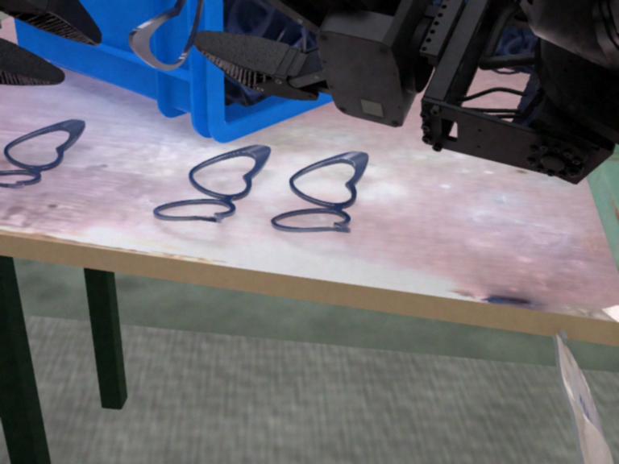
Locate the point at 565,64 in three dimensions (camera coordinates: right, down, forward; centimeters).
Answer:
(12.3, -8.0, 34.4)

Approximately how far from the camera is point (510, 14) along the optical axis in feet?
1.347

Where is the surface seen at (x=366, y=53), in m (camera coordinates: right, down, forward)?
(0.031, -0.096, 0.386)

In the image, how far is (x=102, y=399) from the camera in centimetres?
135.3

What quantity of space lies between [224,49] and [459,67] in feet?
0.591

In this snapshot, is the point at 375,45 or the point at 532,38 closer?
the point at 375,45

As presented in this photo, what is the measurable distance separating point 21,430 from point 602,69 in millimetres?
891

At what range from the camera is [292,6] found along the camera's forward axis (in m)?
0.402

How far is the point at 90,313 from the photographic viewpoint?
1257 millimetres

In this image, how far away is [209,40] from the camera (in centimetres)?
49.5

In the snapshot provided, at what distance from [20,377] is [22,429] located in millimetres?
90

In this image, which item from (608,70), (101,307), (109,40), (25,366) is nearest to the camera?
(608,70)

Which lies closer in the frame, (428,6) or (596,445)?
(596,445)

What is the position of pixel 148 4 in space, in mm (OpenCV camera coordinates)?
(-147, -208, 655)

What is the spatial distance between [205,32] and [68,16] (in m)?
0.097

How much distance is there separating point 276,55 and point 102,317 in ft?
2.921

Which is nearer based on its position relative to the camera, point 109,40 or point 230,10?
point 230,10

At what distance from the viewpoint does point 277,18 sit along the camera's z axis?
650 mm

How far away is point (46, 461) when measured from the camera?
1.033 metres

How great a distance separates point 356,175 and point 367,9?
219 mm

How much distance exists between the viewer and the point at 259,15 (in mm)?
643

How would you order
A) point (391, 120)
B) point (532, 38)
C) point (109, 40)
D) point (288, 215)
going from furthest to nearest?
point (532, 38)
point (109, 40)
point (288, 215)
point (391, 120)

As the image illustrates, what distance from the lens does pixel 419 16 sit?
395mm
